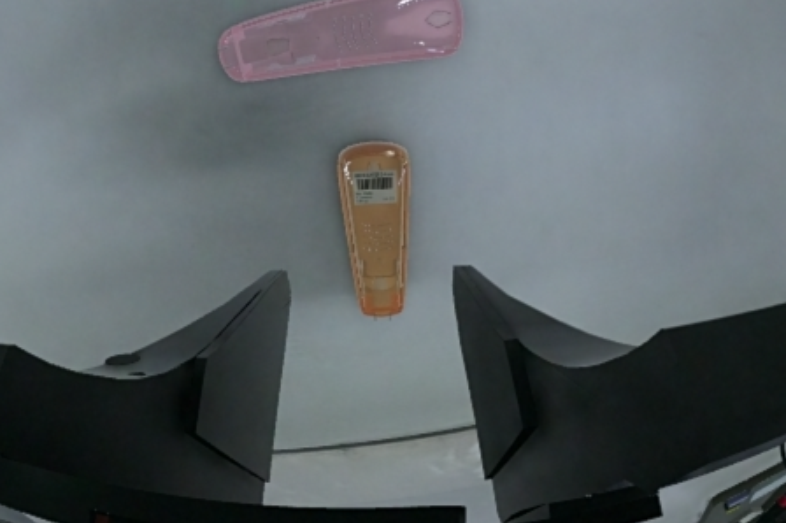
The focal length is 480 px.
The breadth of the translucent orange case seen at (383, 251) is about 1.0 inches.
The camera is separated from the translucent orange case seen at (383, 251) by 8.0 inches.
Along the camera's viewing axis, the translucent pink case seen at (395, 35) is 6.1 inches out.
